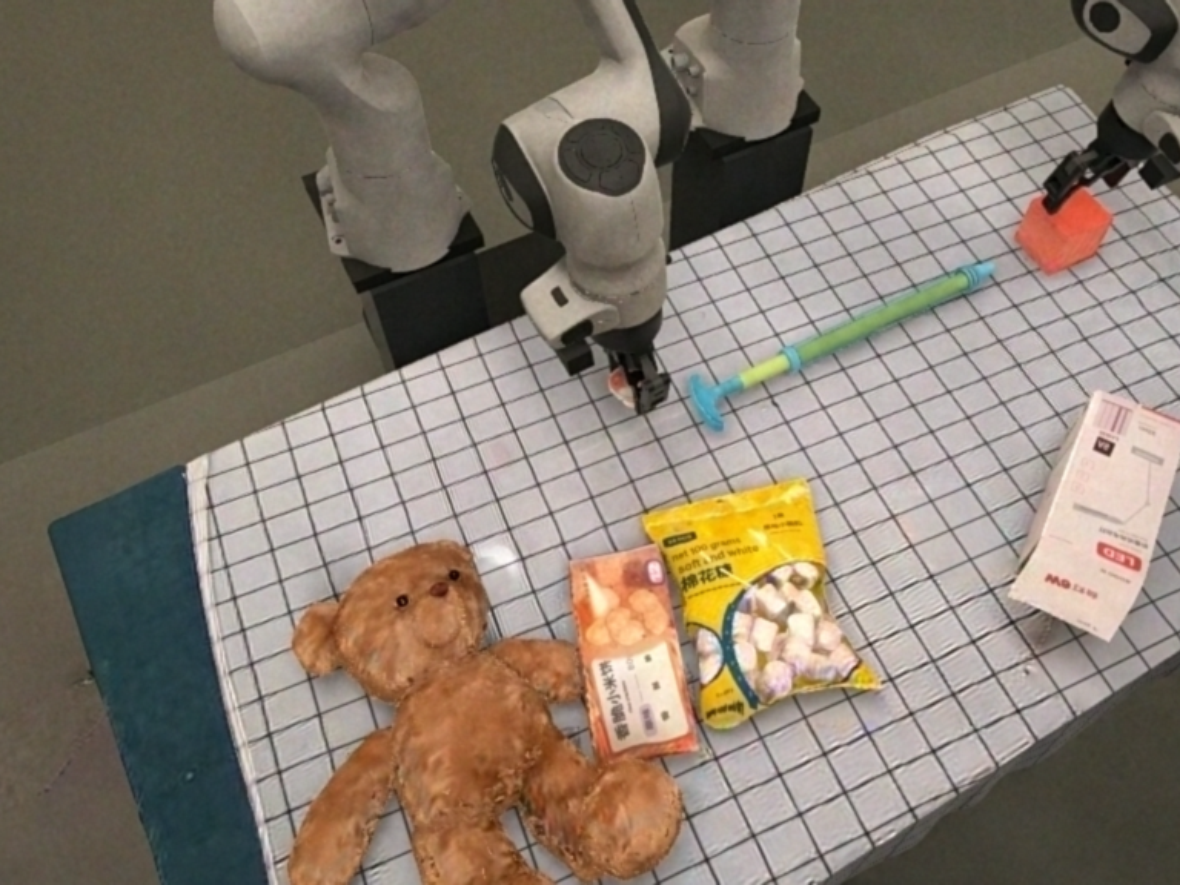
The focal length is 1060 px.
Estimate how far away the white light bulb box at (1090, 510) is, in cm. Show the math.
Actual size ≈ 12.5 cm
Edges: (1043, 492), (1156, 535)
Size in pixels = √((1156 − 1043)² + (535 − 492)²) = 121 px
Distance from the camera = focal length × actual size ÷ size in pixels = 1060 × 12.5 ÷ 121 = 109.5 cm
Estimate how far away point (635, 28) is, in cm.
87.9
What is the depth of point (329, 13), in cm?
100.0
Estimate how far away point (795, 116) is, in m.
1.436
